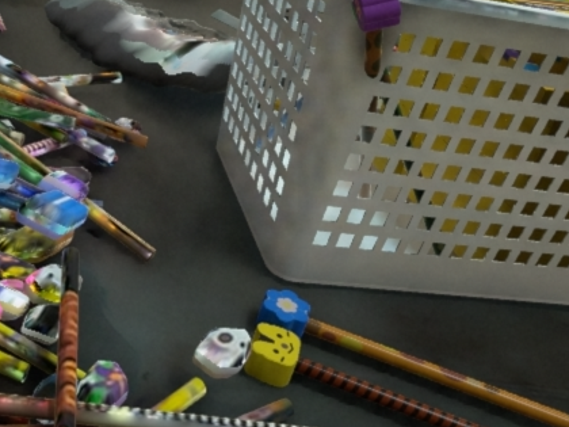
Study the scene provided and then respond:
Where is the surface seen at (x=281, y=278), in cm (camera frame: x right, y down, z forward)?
(-0.4, 3.3, 41.5)

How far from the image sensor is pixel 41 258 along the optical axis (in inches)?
14.16

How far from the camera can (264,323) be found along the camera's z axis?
0.370m

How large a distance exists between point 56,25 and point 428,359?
387 mm

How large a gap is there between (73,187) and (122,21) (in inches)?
8.90

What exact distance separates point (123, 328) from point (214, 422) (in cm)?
8.0

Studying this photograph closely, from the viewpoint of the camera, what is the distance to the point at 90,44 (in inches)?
22.10

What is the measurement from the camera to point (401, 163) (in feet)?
1.735

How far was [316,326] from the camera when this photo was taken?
374 millimetres

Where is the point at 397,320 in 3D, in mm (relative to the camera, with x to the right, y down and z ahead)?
(55, 53, 416)

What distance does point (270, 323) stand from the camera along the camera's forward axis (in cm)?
36.9

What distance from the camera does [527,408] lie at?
37.6 centimetres

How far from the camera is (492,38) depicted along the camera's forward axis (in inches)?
13.65
